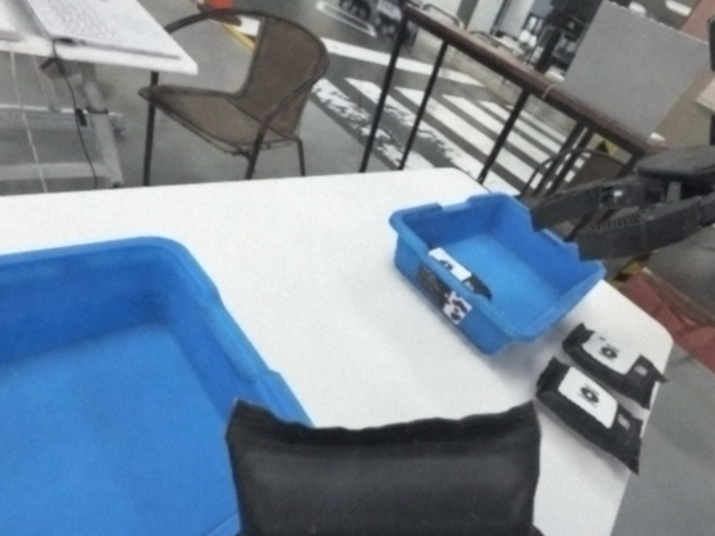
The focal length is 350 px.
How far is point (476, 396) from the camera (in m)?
0.390
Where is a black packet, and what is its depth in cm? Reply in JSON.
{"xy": [586, 417], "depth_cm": 38.3}
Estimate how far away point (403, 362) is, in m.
0.386
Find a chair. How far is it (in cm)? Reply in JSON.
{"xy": [255, 125], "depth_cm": 142.1}
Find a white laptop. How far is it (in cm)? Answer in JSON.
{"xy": [99, 29], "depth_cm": 77.9}
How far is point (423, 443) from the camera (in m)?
0.085
